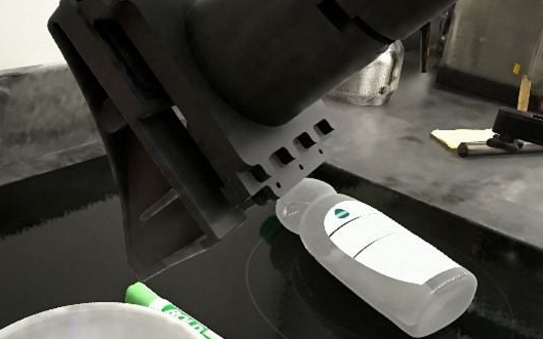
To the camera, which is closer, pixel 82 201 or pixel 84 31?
pixel 84 31

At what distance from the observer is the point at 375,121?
0.881 meters

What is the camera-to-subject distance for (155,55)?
190 mm

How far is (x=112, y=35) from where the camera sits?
197 mm

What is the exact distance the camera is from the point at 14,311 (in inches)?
15.77

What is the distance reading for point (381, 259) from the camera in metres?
0.430

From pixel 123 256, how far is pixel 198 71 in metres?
0.320

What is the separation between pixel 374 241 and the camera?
0.448 m

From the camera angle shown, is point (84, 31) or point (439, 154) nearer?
point (84, 31)

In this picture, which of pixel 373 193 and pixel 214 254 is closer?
pixel 214 254

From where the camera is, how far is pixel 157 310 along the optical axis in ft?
0.933

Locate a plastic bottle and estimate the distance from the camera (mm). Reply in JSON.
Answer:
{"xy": [338, 241], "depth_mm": 457}

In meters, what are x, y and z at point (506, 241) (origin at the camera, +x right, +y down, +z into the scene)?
(0.250, 0.076, 0.580)

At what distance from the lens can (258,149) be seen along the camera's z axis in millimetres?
198

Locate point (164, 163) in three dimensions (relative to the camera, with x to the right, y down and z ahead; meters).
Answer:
(-0.038, -0.002, 0.196)

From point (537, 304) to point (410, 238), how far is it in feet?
0.452

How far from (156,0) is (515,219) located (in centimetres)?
54.4
